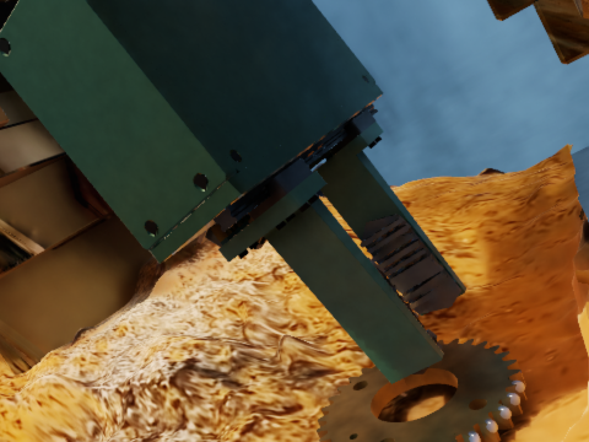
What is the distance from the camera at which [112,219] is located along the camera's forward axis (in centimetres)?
39.1

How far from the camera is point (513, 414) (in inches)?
8.06

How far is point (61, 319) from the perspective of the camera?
35.3cm

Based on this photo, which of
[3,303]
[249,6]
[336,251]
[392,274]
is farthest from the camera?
[3,303]

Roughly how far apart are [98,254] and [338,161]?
187 millimetres

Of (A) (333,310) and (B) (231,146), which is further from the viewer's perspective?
(A) (333,310)

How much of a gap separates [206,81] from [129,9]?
3.1 cm

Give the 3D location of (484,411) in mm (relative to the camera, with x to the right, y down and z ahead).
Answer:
(62, 62, 202)

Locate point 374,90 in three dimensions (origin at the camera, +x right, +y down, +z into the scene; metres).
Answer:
(0.038, -0.062, 0.291)

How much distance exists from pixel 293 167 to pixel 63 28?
83 mm

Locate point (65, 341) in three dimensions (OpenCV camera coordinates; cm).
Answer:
(-13.3, 7.0, 35.1)

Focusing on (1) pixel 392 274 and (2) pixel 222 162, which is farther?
(1) pixel 392 274

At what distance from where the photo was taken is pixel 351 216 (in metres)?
0.273

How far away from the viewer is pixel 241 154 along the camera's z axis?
0.600 feet

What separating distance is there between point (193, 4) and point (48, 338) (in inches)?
8.77

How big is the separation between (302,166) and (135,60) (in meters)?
0.068

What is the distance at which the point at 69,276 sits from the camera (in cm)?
36.3

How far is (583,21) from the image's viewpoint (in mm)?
213

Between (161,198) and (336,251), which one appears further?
(336,251)

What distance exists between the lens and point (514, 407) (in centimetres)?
20.4

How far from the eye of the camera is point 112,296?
0.377 metres

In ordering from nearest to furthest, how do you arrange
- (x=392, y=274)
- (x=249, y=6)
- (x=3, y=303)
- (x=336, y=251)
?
(x=336, y=251) < (x=249, y=6) < (x=392, y=274) < (x=3, y=303)

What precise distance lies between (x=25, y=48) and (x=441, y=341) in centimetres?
19.3
